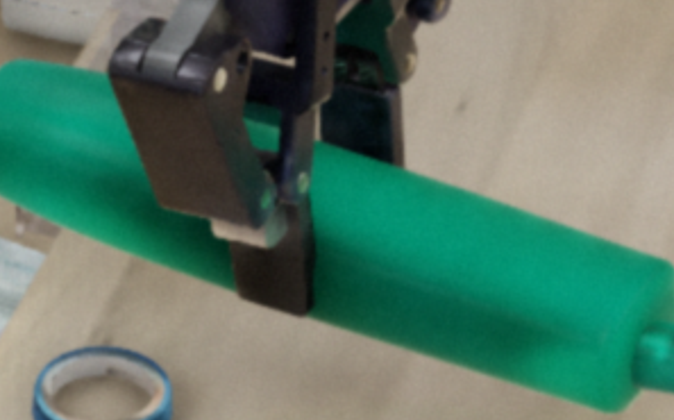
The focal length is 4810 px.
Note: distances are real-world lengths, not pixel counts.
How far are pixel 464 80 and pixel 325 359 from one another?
13.3cm

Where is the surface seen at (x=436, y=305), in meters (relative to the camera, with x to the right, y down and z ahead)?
(0.025, 0.024, 1.198)

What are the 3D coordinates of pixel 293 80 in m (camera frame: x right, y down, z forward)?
(-0.010, -0.032, 1.172)

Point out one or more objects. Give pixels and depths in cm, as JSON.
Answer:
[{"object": "green squeeze bottle", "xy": [504, 305], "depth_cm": 119.1}]

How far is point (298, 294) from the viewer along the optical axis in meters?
1.21

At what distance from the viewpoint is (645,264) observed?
119.8 cm

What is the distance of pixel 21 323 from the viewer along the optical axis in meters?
1.32

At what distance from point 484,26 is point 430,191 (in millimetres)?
215

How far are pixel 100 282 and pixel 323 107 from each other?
120 mm

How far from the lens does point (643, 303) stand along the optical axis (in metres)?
1.19

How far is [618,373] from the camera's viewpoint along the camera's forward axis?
1.19 metres

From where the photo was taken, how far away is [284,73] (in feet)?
3.87

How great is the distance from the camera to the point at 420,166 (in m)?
1.37

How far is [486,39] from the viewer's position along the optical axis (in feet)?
4.67
